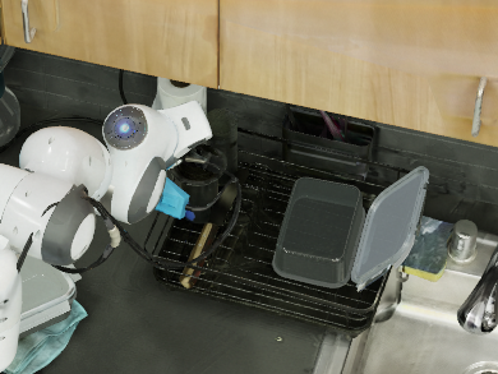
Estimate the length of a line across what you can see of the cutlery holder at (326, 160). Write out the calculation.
Real size: about 15.5 cm
Opposite edges: (282, 131), (371, 154)
Apparent size = sqrt((371 - 282)^2 + (154 - 131)^2) = 92 px
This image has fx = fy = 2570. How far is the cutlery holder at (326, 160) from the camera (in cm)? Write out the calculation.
Distance = focal length * real size / apparent size = 2570 * 15.5 / 92 = 433.0 cm
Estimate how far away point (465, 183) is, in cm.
441.1
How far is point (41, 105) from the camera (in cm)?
453.3
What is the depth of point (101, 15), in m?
3.845
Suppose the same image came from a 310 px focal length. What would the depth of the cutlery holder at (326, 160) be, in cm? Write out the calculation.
Distance = focal length * real size / apparent size = 310 * 15.5 / 92 = 52.2 cm
